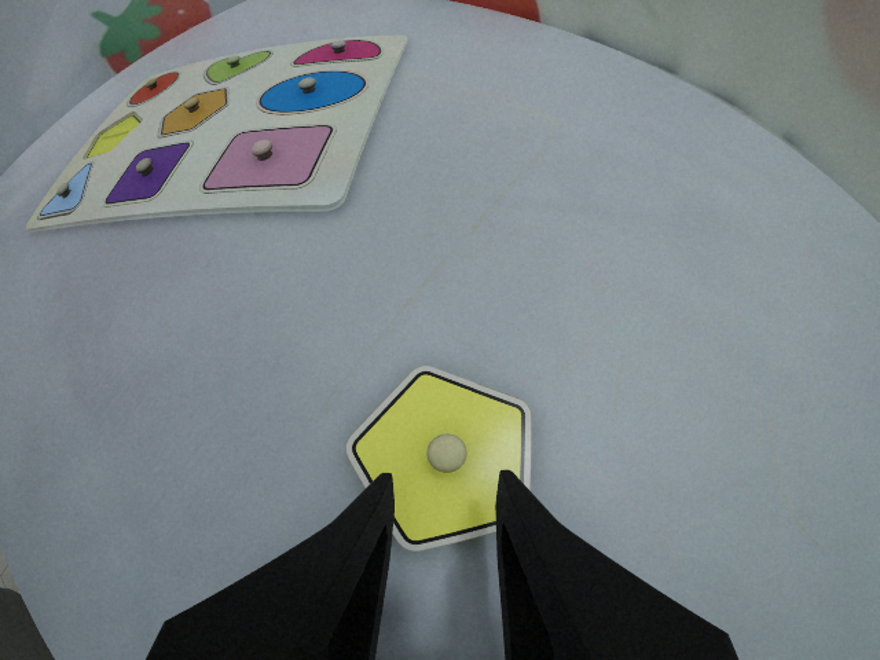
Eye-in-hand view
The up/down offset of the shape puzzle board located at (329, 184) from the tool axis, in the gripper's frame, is seventy-eight millimetres up.
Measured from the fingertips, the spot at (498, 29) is four hundred two millimetres away.
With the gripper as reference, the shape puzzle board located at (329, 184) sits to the left.
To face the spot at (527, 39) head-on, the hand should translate seventy-one millimetres right and two hundred twenty-two millimetres up.
